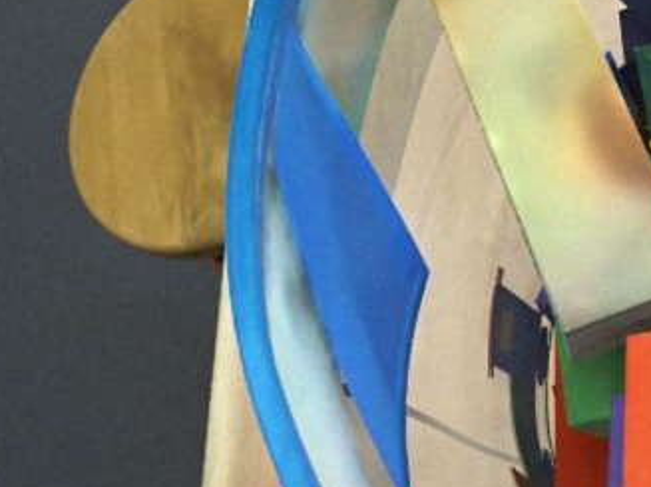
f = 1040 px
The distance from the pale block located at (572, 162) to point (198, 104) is 825 millimeters.
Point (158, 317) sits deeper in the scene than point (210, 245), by 834 millimeters.
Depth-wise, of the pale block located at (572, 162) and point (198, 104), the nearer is the pale block located at (572, 162).
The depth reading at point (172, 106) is 1065 millimeters.
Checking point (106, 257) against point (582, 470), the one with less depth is point (582, 470).
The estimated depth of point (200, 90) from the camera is 1056 millimeters.
